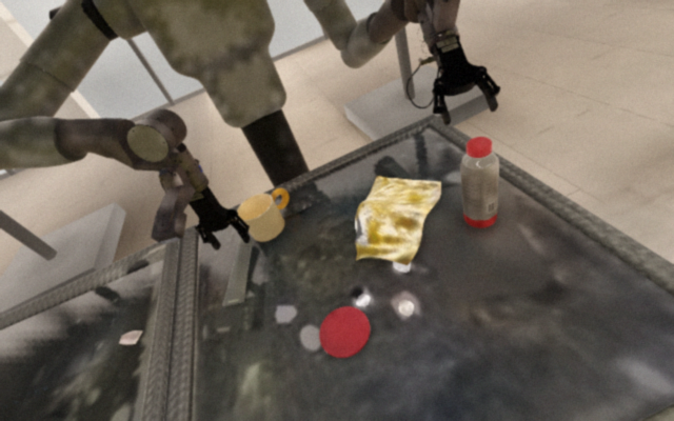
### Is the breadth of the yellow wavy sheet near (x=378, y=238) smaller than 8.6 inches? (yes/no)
Yes.

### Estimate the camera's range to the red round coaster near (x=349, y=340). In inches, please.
The camera sees the red round coaster near (x=349, y=340) at a depth of 20.6 inches.

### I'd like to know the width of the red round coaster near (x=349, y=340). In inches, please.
A grasp on the red round coaster near (x=349, y=340) requires a jaw opening of about 3.5 inches.

